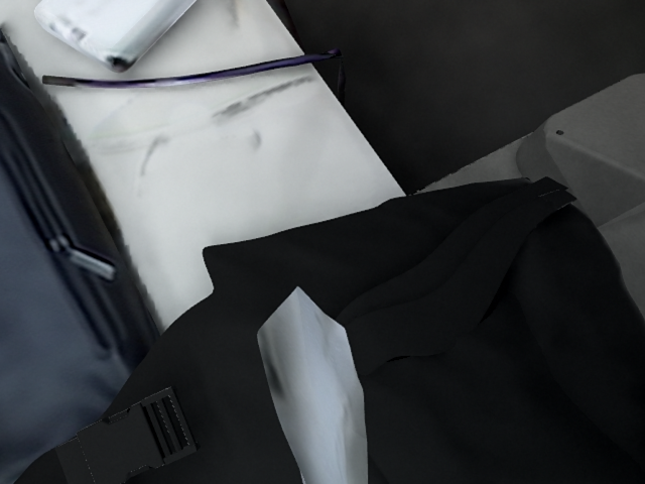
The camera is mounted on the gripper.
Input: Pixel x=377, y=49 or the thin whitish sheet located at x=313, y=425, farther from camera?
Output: Probably pixel x=377, y=49.
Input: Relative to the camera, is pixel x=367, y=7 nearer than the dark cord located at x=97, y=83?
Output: nope
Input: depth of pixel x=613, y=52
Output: Close to 122.2 cm.
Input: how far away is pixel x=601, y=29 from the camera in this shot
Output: Maybe 123.2 cm.
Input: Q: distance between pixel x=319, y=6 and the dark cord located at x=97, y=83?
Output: Roughly 96.1 cm.
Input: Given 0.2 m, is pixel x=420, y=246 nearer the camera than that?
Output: nope
